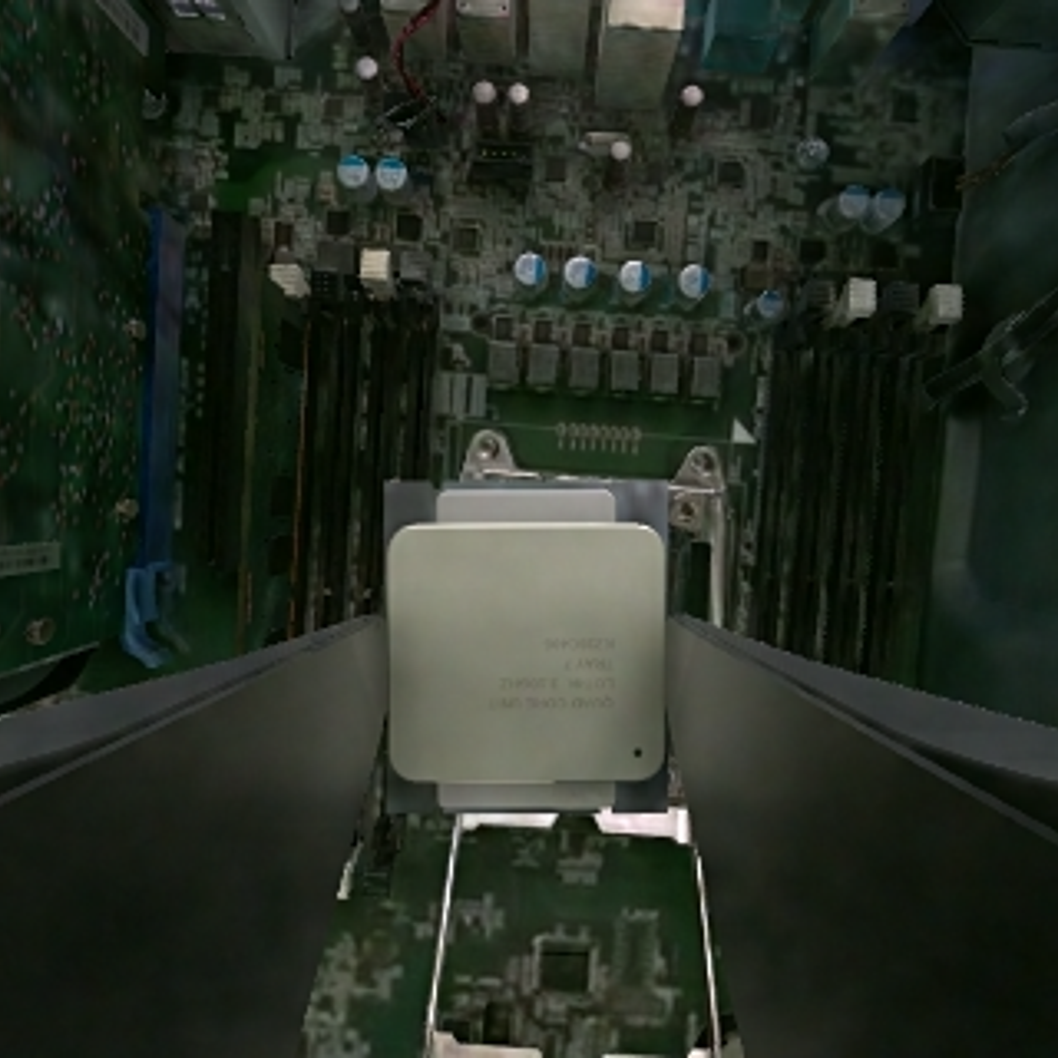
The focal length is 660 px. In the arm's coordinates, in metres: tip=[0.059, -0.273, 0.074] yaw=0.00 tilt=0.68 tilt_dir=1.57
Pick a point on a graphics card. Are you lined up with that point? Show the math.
Graphics card: pixel (14, 454)
Spot straight below the gripper: (528, 581)
Offset right in the picture ≈ -0.095 m
Offset up in the picture ≈ 0.030 m
Picture right, in the arm's axes = (cos(yaw), sin(yaw)) = (cos(0.00), sin(0.00)) = (1.000, 0.000)
Picture up, in the arm's axes = (-sin(yaw), cos(yaw)) = (0.000, 1.000)
Move = offset right × picture right + offset up × picture up = -0.095 × (1.000, 0.000) + 0.030 × (0.000, 1.000) = (-0.095, 0.030) m
New position = tip + move = (0.059, -0.273) + (-0.095, 0.030) = (-0.036, -0.243) m
Distance to move = √((-0.095)² + 0.030²) = 0.100 m
Lined up (within 0.02 m)? 0.100 ≥ 0.02, so no
